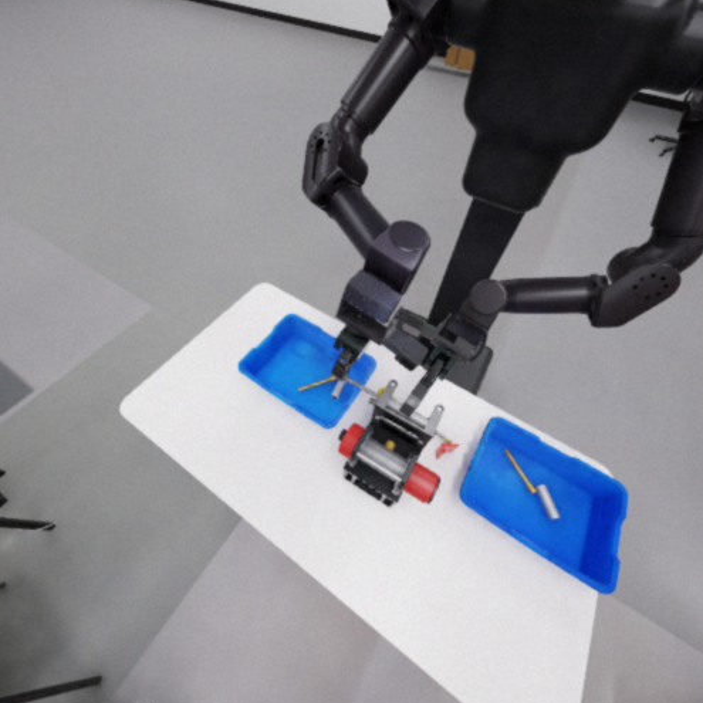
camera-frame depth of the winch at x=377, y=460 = 62.4 centimeters
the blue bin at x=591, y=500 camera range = 75.3 centimeters
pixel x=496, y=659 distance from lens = 59.9 centimeters
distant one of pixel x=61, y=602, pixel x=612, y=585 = pixel x=61, y=602
